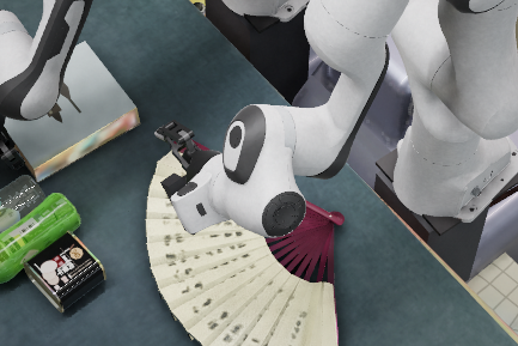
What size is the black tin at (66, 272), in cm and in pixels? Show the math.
Physical size ≈ 9.6 cm
Edges: (46, 246), (83, 295)
Apparent size = √((83 - 46)² + (295 - 246)²) = 61 px
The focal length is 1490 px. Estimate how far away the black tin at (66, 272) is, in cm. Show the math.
Distance from the camera = focal length × physical size / apparent size = 1490 × 9.6 / 61 = 234.5 cm
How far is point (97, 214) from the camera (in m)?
2.42
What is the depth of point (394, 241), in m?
2.42
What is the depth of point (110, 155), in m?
2.48
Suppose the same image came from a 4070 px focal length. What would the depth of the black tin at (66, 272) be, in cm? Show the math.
Distance from the camera = focal length × physical size / apparent size = 4070 × 9.6 / 61 = 640.5 cm
